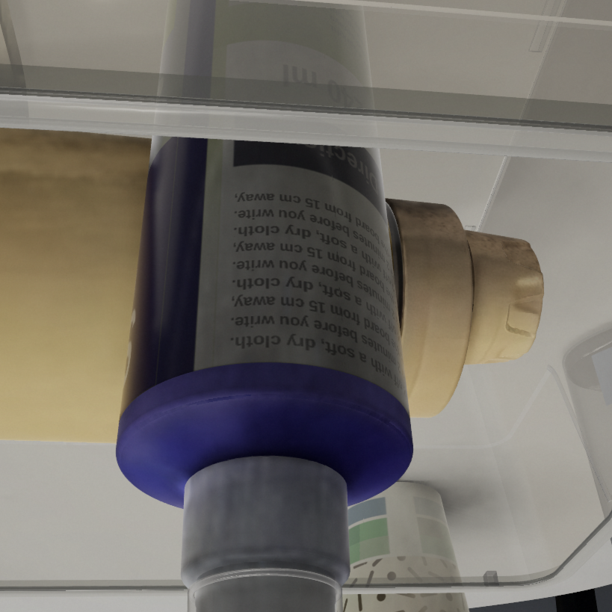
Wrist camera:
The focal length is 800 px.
Range to point x=200, y=290 in cm? Digits only.
=> 13.0
Can you tell me which is farther away, point x=284, y=545 or point x=353, y=492?
=> point x=353, y=492
Where along the depth axis is point x=371, y=435, counting from the camera in cm? Digits only.
=> 12.7
Range to point x=404, y=422 in cm? Digits only.
=> 13.0
Guess how far point x=341, y=260 is from the lens. Measure in cm. Digits only.
=> 13.6
I'd like the distance from the camera to point x=296, y=415. Measure in cm. Digits only.
=> 12.0
